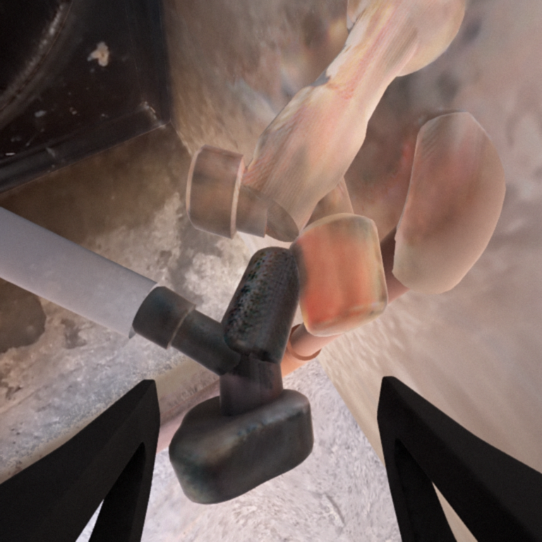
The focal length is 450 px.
The depth of the tap handle at (262, 435) is 109 mm.
The distance from the camera to point (111, 45) is 379 mm.
Given point (188, 425) and point (191, 514), the farther one from the lens is point (191, 514).
Between point (30, 365) and point (410, 418), the one lying at greater depth is point (30, 365).
